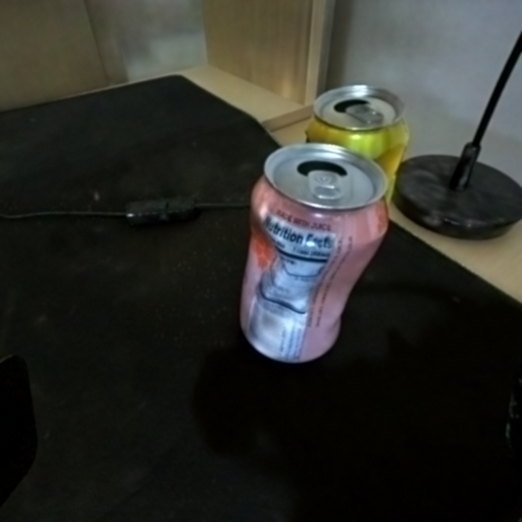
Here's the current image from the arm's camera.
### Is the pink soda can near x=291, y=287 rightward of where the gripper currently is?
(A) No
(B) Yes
(B) Yes

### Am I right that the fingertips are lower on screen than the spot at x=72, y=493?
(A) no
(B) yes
(A) no

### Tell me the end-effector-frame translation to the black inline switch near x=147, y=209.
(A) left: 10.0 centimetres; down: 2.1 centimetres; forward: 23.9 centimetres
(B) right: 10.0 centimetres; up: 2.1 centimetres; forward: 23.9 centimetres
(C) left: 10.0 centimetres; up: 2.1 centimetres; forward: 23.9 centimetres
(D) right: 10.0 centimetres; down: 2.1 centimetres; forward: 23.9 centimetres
(C) left: 10.0 centimetres; up: 2.1 centimetres; forward: 23.9 centimetres

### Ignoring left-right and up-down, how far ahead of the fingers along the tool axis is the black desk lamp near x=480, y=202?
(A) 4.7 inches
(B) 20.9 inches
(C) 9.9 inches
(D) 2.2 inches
(C) 9.9 inches

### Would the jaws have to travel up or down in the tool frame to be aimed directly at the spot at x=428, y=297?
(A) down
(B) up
(A) down

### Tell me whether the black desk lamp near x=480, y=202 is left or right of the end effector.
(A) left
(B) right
(B) right

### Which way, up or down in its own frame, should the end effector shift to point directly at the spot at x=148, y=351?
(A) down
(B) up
(A) down

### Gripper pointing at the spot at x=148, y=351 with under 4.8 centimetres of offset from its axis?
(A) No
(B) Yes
(A) No

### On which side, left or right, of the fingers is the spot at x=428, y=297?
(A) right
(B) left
(A) right

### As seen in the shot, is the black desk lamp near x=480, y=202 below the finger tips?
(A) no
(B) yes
(A) no

